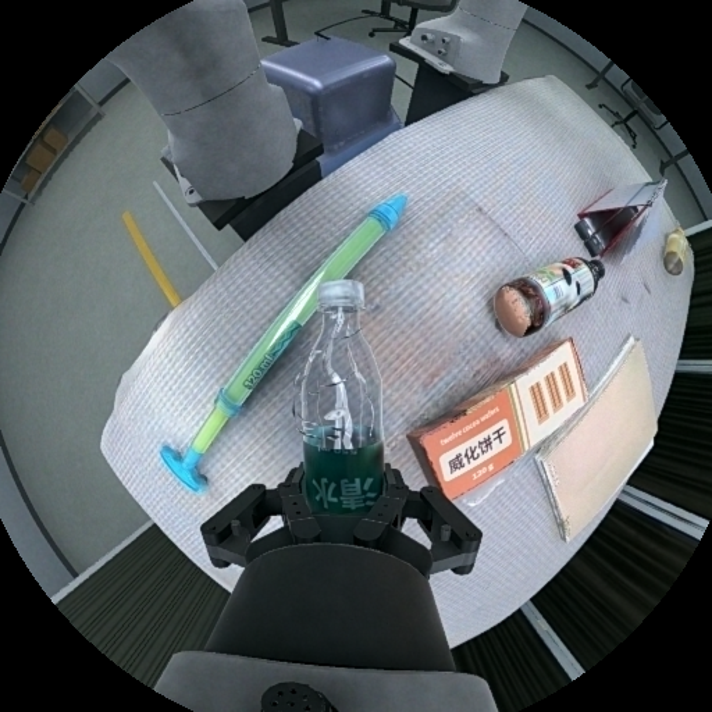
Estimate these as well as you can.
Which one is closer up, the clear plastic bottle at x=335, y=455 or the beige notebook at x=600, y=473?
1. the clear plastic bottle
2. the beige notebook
1

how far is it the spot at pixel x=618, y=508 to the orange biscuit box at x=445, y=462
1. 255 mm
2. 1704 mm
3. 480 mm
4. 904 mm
4

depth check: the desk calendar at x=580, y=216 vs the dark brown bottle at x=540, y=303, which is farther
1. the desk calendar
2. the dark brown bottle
1

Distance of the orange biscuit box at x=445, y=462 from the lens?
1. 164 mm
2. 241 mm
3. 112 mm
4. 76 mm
2

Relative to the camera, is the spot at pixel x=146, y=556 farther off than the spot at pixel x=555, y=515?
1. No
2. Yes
2

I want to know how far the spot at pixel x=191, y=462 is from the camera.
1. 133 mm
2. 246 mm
2

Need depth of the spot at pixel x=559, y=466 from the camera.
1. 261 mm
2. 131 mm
1

